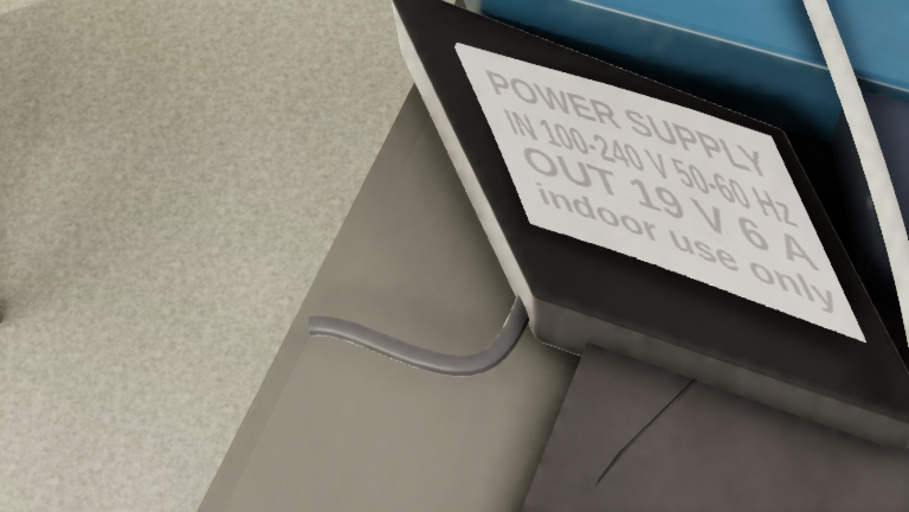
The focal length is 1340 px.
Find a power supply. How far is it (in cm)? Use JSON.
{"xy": [610, 191], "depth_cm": 42.4}
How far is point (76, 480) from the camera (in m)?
1.255
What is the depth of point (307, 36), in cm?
149.3
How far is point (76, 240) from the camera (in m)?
1.383
